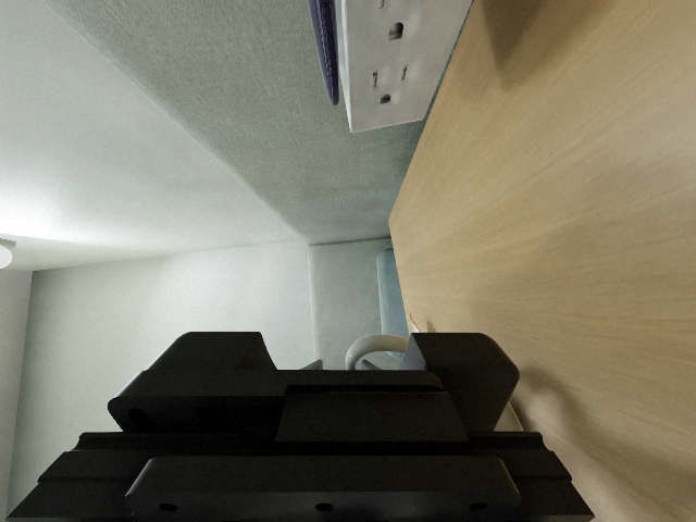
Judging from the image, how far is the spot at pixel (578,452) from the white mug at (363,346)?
roughly 11.1 cm
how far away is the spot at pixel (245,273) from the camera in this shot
roughly 117.3 cm
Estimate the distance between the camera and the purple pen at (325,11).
roughly 7.8 cm
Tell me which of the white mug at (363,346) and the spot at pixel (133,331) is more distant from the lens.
the spot at pixel (133,331)
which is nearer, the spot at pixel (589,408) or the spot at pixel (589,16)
the spot at pixel (589,16)
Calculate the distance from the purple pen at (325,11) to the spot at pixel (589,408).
roughly 19.1 cm
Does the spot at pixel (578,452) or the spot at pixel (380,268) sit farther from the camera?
the spot at pixel (380,268)
